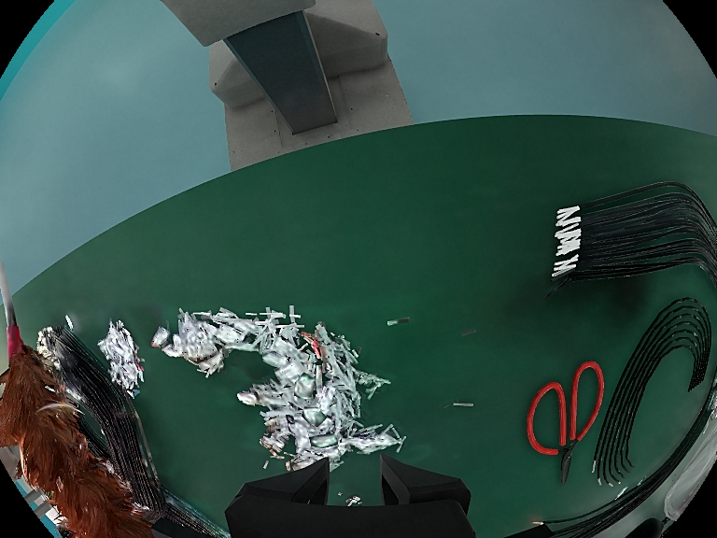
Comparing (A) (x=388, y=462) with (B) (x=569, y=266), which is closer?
(A) (x=388, y=462)

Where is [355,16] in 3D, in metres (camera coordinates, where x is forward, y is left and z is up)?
(0.481, 0.008, 0.610)

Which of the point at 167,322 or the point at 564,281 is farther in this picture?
the point at 167,322

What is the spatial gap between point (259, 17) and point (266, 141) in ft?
1.447

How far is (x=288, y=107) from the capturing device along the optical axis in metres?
0.519

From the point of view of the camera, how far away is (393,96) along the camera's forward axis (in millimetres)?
635

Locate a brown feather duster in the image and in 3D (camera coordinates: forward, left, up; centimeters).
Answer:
(64,388), at (13.2, 26.1, -10.6)

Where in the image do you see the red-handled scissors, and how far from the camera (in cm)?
(555, 385), 15.4 cm

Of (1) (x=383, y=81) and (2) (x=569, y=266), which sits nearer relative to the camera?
(2) (x=569, y=266)

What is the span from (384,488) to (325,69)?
80.2 cm

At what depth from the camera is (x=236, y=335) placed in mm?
161

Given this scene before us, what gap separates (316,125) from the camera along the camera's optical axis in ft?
2.099

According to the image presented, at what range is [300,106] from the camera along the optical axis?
52.9cm

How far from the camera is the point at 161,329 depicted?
164 millimetres

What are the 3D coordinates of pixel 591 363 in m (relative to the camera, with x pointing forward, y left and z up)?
(0.152, -0.177, -0.072)

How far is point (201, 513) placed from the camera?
0.616 feet

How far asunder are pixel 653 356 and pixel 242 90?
912 mm

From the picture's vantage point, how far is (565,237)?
145mm

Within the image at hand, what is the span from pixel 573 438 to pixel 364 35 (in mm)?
792
